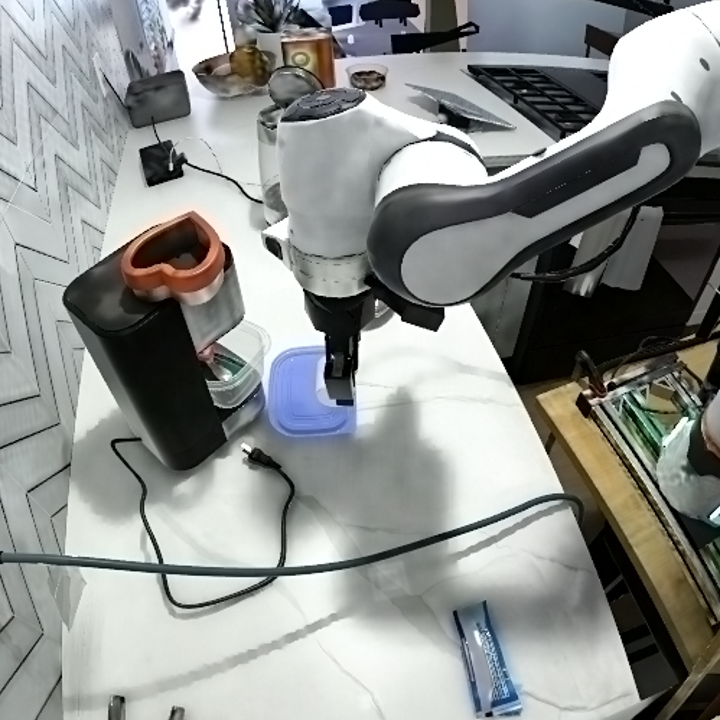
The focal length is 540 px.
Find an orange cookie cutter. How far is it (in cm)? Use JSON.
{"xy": [178, 287], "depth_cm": 47.4}
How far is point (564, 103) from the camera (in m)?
1.246
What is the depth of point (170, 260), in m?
0.536
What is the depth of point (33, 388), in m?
0.644
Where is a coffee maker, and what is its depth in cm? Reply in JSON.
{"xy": [176, 385], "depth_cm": 57.5}
